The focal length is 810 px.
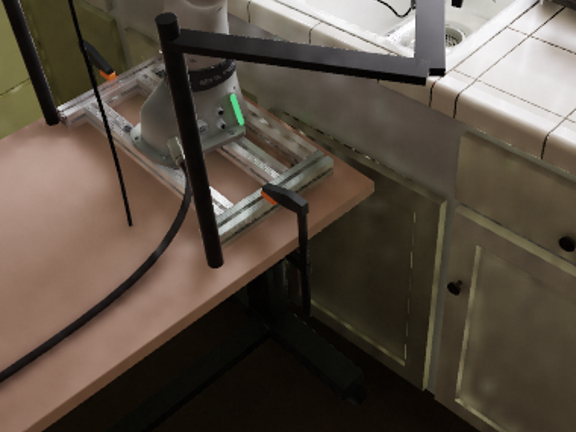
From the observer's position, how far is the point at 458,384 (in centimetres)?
172.3

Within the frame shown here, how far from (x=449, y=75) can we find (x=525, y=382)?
63.3cm

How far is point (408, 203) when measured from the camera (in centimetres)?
147.4

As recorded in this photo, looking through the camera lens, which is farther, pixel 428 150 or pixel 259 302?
pixel 259 302

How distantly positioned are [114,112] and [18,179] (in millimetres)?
219

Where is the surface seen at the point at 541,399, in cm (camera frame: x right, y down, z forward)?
(48.1, 34.8, 154.4)

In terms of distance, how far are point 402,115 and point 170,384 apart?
2.967 feet

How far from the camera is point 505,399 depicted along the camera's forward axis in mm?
1634

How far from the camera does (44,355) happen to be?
120.6 cm

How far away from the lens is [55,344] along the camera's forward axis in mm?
1211

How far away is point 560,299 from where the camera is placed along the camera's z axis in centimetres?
134.4

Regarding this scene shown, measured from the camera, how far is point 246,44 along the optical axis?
0.979 meters

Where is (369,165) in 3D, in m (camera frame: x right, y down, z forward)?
(0.150, -0.093, 1.495)

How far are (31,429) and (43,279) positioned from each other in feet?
0.888

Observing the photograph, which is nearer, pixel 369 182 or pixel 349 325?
pixel 369 182

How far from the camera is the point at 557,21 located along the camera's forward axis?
4.497ft

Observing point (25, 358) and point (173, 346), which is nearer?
point (25, 358)
